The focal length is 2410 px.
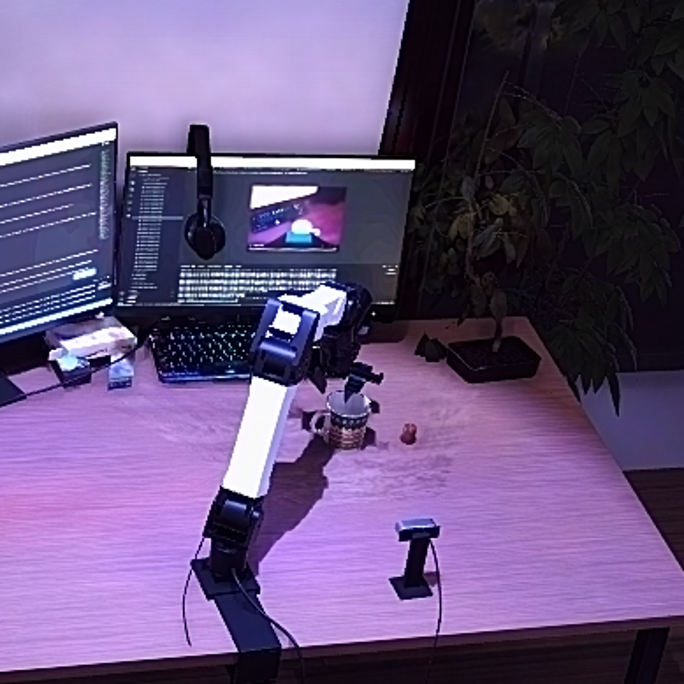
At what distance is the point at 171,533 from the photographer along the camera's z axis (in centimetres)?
406.8

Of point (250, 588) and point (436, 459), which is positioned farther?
point (436, 459)

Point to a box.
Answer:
(97, 338)

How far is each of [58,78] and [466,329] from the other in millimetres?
996

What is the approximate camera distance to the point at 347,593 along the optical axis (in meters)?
3.999

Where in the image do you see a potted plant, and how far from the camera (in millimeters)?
(502, 366), 4586 millimeters

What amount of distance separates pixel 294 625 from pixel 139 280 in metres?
0.803

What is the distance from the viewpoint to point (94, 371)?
438.2cm

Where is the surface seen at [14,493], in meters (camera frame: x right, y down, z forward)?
(-0.551, 0.255, 4.100)

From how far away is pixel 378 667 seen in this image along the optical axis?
16.409 feet

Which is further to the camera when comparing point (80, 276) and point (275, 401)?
point (80, 276)

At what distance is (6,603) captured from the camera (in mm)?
3856

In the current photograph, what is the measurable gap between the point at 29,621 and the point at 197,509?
42.3 cm

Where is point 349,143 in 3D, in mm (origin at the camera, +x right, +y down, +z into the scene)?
(13, -370, 4491)

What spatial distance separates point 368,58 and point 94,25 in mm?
517

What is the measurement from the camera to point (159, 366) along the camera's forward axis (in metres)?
4.453

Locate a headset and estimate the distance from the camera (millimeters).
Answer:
(210, 240), 4338 millimeters

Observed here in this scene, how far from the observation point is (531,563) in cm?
413.9

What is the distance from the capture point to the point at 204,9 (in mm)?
4251

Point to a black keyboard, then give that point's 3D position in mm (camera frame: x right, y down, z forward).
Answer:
(176, 352), at (-304, 19, 4467)
